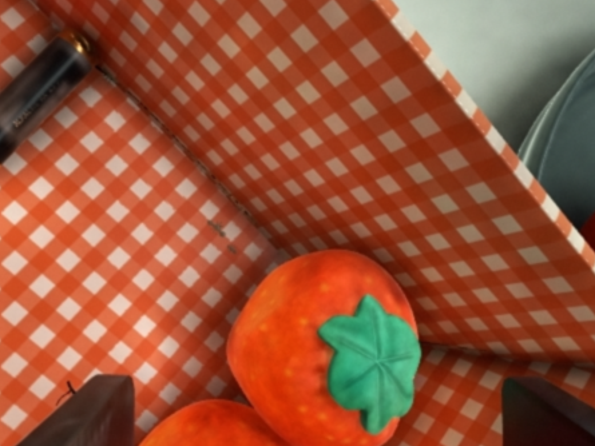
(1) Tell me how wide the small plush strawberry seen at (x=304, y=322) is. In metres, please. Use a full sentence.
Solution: The small plush strawberry seen at (x=304, y=322) is roughly 0.053 meters across.
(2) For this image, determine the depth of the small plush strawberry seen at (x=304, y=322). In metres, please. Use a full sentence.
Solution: The camera's distance to the small plush strawberry seen at (x=304, y=322) comes out to 0.142 meters.
